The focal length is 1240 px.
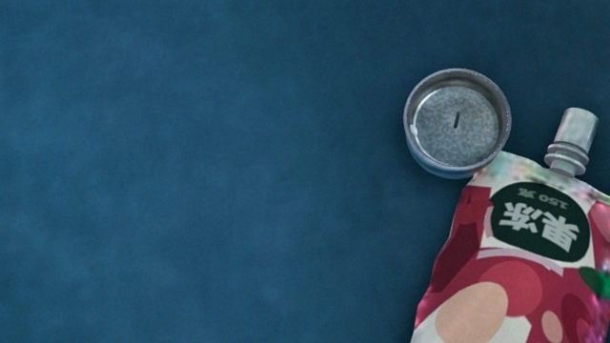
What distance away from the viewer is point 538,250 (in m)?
0.56

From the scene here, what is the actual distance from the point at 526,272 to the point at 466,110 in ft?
0.30

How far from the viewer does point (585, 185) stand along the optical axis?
58.9cm

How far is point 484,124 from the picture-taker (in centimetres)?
59.8

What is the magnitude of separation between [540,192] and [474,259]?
0.05 m

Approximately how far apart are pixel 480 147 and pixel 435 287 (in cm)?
7.2

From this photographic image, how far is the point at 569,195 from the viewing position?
58.2 cm

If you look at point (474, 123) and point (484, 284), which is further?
point (474, 123)

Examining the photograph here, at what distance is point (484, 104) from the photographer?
601mm

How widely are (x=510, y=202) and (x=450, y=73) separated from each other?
0.226 feet

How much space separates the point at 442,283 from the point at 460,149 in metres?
0.07

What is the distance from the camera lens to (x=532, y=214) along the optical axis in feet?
1.87

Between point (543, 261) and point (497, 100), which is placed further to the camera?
point (497, 100)

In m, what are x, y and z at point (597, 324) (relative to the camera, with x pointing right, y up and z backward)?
(0.133, -0.070, -0.567)

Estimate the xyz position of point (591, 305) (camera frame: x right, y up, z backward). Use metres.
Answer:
(0.130, -0.061, -0.566)

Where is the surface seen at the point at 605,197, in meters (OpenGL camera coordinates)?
(0.142, -0.012, -0.588)

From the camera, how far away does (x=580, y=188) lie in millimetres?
587

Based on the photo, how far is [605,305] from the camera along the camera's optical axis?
57.2cm

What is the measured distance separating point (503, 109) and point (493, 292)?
0.09 m

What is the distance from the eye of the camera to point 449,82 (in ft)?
1.98
